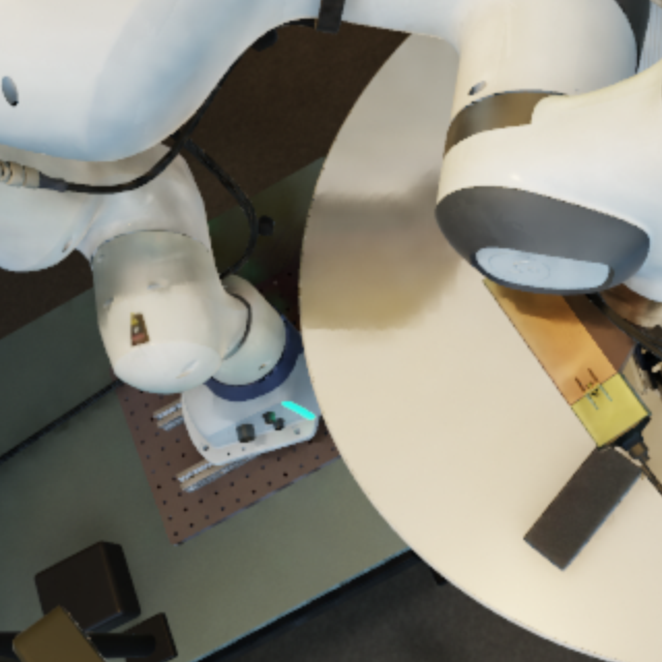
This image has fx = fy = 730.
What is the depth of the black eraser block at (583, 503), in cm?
70.7
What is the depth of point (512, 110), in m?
0.348
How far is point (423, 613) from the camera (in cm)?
182.1
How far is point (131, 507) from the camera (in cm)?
106.4
